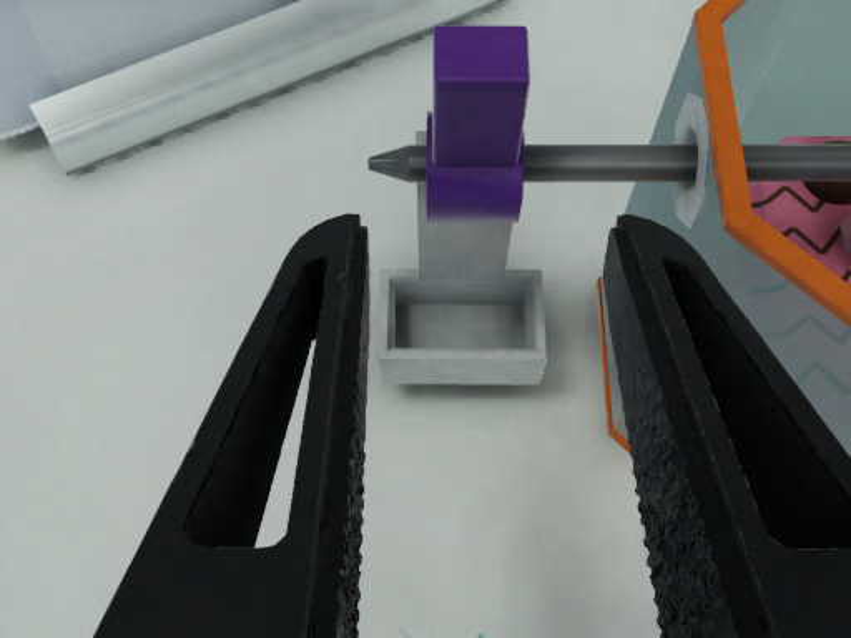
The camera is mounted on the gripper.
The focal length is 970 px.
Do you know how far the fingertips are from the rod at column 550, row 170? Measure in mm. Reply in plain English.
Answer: Distance from the fingertips to the rod at column 550, row 170: 45 millimeters.
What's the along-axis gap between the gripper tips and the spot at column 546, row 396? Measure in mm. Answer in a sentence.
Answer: In the pointing direction, the distance still to close between the jaws and the spot at column 546, row 396 is 70 millimeters.
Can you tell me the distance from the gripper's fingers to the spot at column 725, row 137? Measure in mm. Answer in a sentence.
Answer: Distance from the claw tips to the spot at column 725, row 137 is estimated at 51 millimeters.
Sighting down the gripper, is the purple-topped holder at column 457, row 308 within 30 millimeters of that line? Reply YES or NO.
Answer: NO
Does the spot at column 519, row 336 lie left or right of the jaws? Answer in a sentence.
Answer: To grasp the spot at column 519, row 336, the jaws have to slide right.
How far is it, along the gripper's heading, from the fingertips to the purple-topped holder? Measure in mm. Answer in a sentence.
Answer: The forward distance from the fingertips along the gripper's axis to the purple-topped holder is 80 millimeters.
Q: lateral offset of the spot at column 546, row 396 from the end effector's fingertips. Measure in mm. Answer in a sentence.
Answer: The off-center distance of the spot at column 546, row 396 from the gripper centerline is 23 millimeters right.
